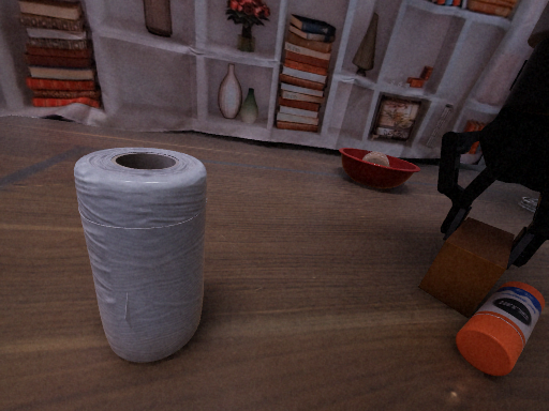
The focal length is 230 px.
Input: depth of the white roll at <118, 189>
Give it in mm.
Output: 76 millimeters
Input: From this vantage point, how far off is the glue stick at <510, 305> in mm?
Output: 167 millimeters
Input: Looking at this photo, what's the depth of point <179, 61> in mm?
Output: 548 millimeters
